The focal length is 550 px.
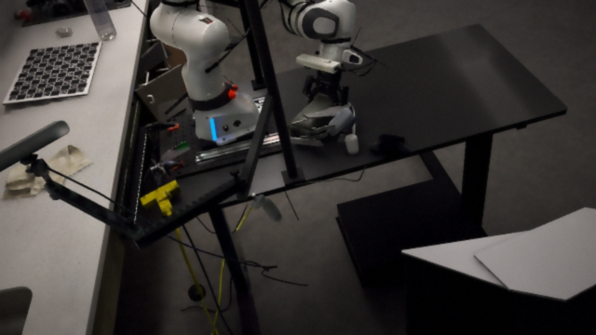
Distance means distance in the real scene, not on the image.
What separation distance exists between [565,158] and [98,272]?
7.113 feet

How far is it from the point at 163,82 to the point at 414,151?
1408 millimetres

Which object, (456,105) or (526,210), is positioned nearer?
(456,105)

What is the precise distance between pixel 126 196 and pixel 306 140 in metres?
0.611

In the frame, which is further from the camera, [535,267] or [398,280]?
[398,280]

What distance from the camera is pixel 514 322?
4.553 ft

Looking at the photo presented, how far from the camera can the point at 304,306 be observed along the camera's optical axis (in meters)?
2.196

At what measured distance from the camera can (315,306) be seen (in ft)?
7.181

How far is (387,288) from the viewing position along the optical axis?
2.205 metres

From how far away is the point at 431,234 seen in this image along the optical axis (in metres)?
2.135

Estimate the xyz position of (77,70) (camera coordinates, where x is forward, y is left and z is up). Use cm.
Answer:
(207.4, 82.9, 36.6)

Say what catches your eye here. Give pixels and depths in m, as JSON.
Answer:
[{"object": "water bottle", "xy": [108, 33], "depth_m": 2.221}, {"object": "checkered calibration board", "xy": [73, 75], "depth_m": 2.046}, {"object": "white panel", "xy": [572, 242], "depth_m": 1.346}]

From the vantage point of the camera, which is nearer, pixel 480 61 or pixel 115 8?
pixel 480 61

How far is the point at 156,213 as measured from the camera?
270.9 cm

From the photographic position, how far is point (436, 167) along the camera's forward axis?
252.7 centimetres

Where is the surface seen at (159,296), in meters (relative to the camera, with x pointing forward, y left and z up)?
(2.334, 0.585, -0.546)

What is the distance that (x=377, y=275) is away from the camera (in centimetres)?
210.2

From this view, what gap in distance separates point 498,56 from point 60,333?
155.1 cm
